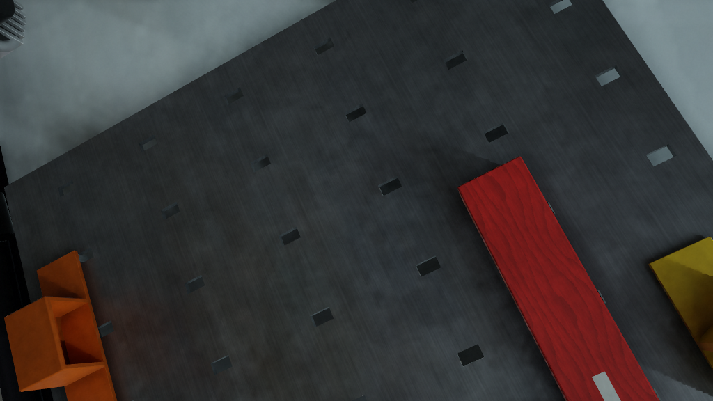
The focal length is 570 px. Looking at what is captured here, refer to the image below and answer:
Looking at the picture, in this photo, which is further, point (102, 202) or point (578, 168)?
point (102, 202)

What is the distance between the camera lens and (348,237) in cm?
31.7

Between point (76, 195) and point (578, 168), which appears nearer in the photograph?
point (578, 168)

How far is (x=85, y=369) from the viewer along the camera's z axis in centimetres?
32.2

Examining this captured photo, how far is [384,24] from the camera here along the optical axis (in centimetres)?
34.1

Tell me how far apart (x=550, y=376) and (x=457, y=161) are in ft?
0.391

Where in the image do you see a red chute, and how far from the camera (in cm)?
[539,276], 25.9 cm

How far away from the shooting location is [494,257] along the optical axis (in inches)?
10.48

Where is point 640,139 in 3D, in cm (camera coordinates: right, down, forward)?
(14.5, -3.1, 28.8)

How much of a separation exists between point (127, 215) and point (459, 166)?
209 mm

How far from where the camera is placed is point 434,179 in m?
0.312

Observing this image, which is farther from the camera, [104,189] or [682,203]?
[104,189]

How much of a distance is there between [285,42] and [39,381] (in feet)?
0.787

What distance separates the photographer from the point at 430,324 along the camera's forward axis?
295 mm

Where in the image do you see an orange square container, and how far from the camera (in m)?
(52, 347), 0.308 m

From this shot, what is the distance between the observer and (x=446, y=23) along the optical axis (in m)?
0.330

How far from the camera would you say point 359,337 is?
30.3cm

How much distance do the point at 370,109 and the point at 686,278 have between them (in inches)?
7.25

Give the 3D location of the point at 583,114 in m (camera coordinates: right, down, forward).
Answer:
(0.120, -0.045, 0.299)
